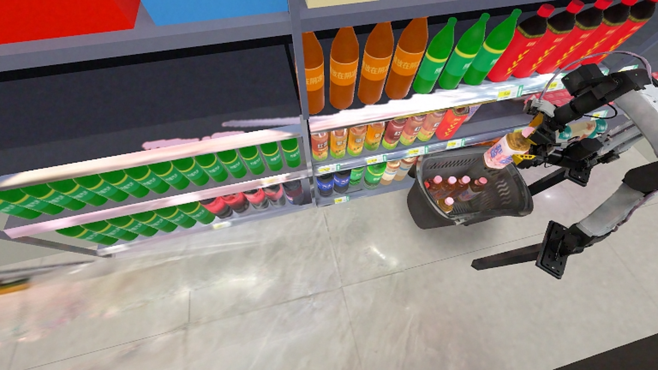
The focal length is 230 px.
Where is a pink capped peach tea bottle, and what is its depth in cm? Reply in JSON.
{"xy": [518, 144], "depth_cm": 83.6}
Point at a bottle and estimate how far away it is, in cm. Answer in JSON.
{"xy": [407, 47], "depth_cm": 61.5}
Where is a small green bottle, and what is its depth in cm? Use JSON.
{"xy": [229, 163], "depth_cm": 84.7}
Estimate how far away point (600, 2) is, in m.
0.662
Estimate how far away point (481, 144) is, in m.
1.245
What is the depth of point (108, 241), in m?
1.174
